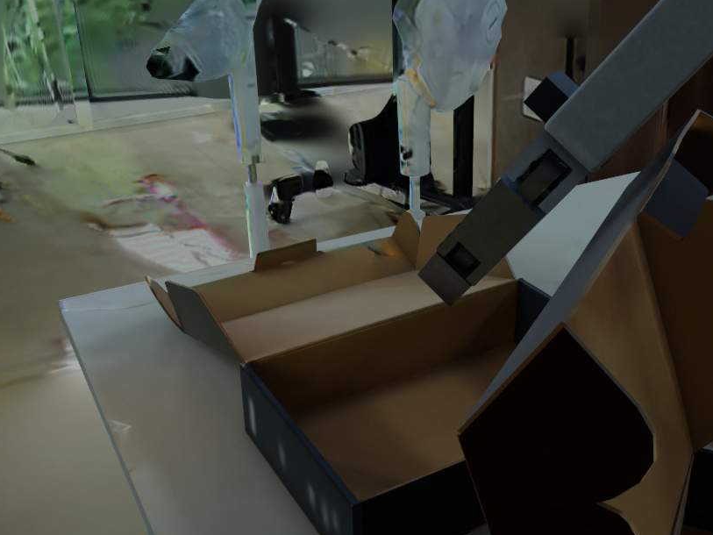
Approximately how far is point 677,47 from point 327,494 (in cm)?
43.2

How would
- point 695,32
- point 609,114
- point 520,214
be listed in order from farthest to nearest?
1. point 520,214
2. point 609,114
3. point 695,32

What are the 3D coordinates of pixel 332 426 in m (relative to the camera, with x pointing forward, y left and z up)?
(0.875, 0.024, -0.159)

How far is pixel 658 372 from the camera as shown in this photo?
0.636 m

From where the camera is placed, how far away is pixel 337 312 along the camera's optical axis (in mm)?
997

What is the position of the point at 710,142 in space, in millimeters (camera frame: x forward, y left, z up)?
(602, -249, 88)

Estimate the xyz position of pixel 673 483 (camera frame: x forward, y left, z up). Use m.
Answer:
(0.637, -0.234, -0.160)

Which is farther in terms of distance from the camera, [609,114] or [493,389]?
[609,114]

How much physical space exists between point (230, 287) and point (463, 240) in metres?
0.604

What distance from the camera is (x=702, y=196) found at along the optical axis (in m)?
0.471

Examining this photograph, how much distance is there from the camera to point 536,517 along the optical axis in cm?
36.5

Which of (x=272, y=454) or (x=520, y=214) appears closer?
(x=520, y=214)

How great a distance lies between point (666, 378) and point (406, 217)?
0.584m

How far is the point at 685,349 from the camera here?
666mm

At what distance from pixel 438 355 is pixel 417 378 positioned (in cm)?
3.6

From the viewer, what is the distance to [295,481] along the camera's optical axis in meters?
0.764

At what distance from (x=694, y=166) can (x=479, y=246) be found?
0.183 metres

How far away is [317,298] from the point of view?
1.110 metres

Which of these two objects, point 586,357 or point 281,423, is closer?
point 586,357

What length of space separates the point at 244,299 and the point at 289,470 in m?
0.370

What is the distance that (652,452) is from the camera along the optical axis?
0.315 m

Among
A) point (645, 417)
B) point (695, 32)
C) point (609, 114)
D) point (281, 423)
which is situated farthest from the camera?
point (281, 423)

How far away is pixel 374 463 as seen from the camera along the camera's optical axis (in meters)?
0.819
